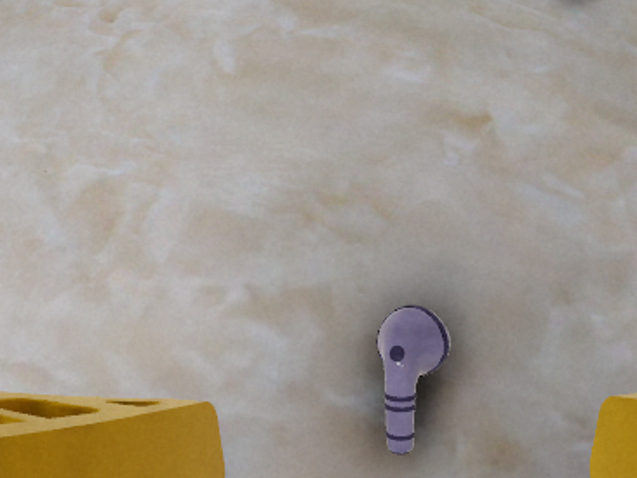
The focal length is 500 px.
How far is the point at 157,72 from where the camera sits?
16.5 centimetres

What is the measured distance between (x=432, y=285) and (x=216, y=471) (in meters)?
0.075

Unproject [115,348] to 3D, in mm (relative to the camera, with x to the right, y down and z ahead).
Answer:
(-55, 29, 123)

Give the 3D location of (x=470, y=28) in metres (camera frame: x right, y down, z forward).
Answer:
(0.052, -0.075, 0.160)

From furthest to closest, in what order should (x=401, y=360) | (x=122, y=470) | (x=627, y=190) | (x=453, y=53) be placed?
(x=453, y=53) > (x=627, y=190) > (x=401, y=360) > (x=122, y=470)

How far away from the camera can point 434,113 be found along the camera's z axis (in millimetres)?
144

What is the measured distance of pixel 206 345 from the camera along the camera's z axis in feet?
0.398

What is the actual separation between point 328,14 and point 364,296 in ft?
0.350

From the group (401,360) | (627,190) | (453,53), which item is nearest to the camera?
(401,360)

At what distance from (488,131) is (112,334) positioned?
122mm

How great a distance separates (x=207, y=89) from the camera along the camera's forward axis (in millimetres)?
158

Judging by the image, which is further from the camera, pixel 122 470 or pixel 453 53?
pixel 453 53

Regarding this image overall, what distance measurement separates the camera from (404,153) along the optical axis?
139mm

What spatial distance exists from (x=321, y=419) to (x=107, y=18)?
0.586 ft

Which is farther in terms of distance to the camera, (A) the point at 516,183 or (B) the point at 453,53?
(B) the point at 453,53

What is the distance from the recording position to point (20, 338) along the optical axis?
0.128m

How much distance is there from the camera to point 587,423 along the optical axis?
10.2 centimetres

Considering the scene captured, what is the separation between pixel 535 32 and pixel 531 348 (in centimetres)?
11.5

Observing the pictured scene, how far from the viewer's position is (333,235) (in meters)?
0.130

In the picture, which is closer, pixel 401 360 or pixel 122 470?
pixel 122 470

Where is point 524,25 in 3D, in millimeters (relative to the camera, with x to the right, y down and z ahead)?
(73, -79, 159)

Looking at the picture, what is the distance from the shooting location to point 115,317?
0.417 ft
